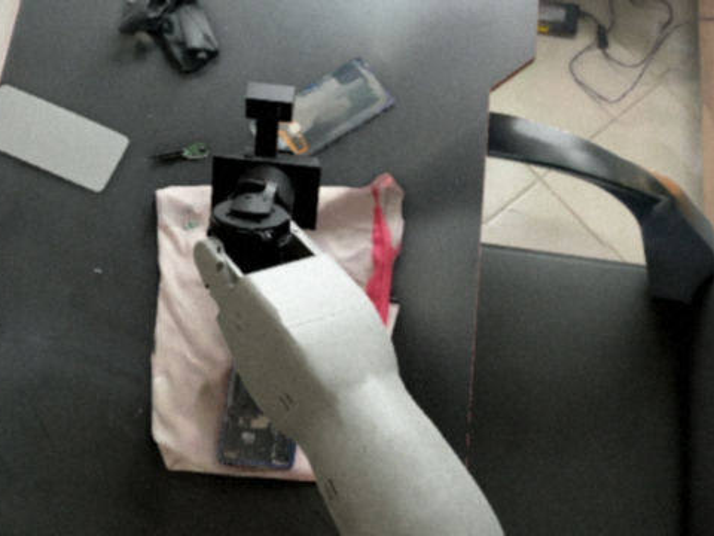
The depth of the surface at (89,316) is 38.1 inches.
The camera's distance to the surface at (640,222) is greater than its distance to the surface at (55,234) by 8.9 inches.
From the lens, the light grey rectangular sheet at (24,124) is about 40.6 inches away.
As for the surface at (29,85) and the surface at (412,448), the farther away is the surface at (29,85).
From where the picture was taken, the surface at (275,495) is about 36.2 inches away.
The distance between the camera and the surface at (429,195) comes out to 40.8 inches.
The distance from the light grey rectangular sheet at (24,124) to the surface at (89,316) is 9.3 inches.
